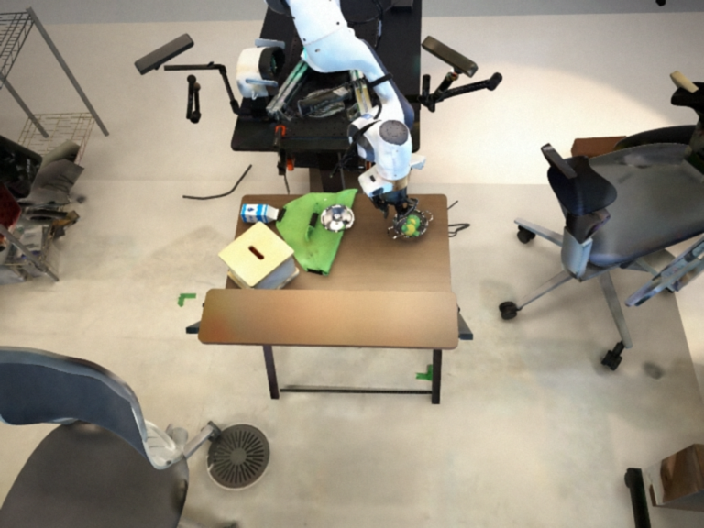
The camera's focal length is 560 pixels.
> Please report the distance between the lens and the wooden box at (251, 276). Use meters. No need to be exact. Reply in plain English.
Close to 1.5 m.
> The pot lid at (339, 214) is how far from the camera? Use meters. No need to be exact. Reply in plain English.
Close to 1.7 m.
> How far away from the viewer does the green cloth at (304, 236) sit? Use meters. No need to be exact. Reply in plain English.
Somewhere near 1.6 m.
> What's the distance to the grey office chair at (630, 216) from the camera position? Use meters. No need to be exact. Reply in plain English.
Its depth is about 1.8 m.
